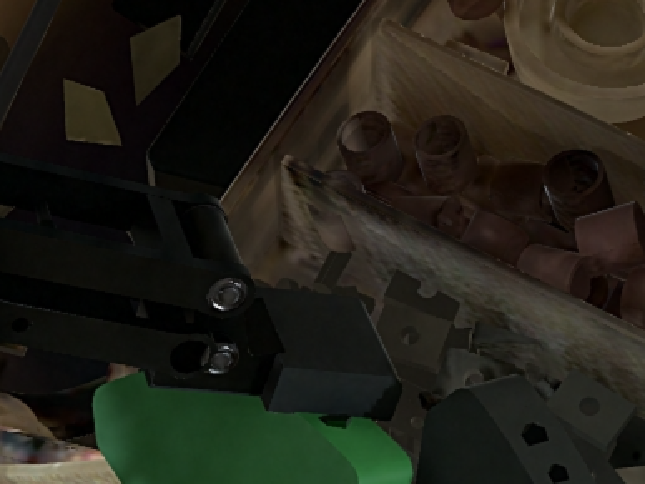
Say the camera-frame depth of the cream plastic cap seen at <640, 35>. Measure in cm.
Approximately 47.4 cm.
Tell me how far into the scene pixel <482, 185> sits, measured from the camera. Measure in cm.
I'd say 46.8 cm.
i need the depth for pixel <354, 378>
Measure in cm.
It's about 30.3 cm away.
